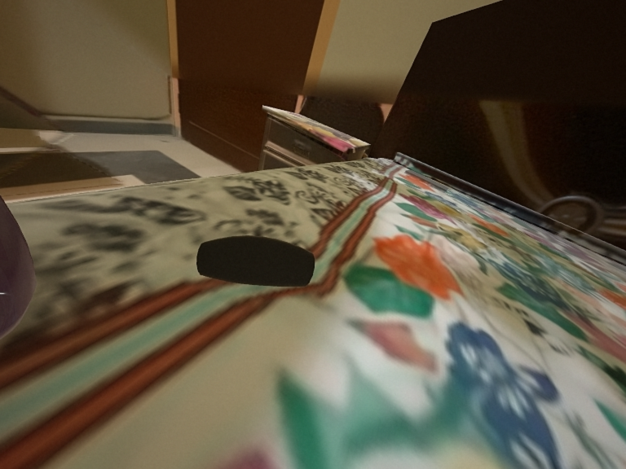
How far from the camera would you say the small black block near (279,265) is (centimeters)? Just the number.
Answer: 11
Tell me which of point (209,243) and point (339,142) sits nearer to the lens.
Answer: point (209,243)
quick check: point (279,265) or point (347,159) closer to cam?
Answer: point (279,265)
Need depth of point (349,138) from the camera. Measure in centimeters. Just the number.
Answer: 82
what's the real distance point (209,243) to the small black block near (279,265)
Measure in centimeters. Just the number.
Answer: 4
